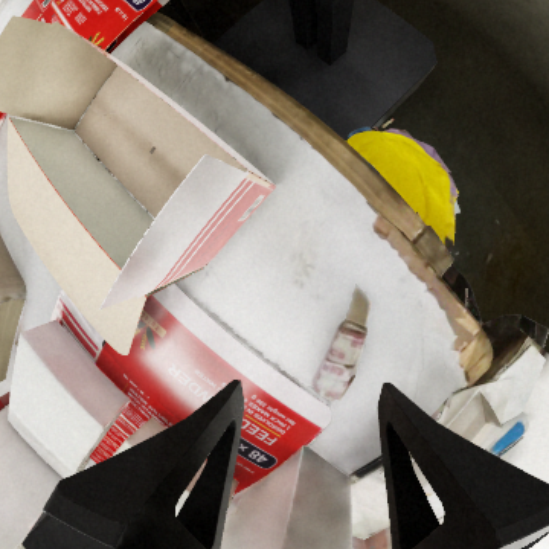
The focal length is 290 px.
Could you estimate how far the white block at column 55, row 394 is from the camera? 22.2 cm
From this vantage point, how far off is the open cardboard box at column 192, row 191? 10.3 cm
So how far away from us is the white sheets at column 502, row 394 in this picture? 22.8 cm
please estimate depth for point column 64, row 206 16.0 cm
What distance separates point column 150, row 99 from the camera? 22.5 cm
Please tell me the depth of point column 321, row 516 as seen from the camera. 19.8 cm
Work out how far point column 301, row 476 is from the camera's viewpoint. 22.8 cm
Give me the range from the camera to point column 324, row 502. 21.6 cm
